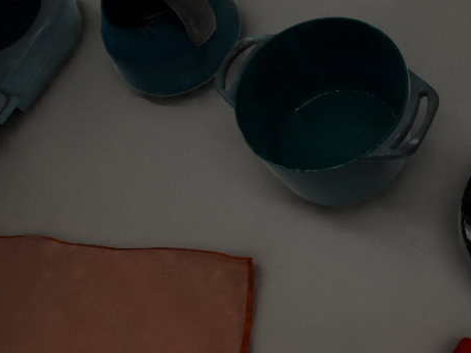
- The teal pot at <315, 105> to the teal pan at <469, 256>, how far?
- Approximately 17 cm
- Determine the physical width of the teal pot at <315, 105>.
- Approximately 13 cm
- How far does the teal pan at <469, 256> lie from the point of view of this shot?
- Approximately 29 cm
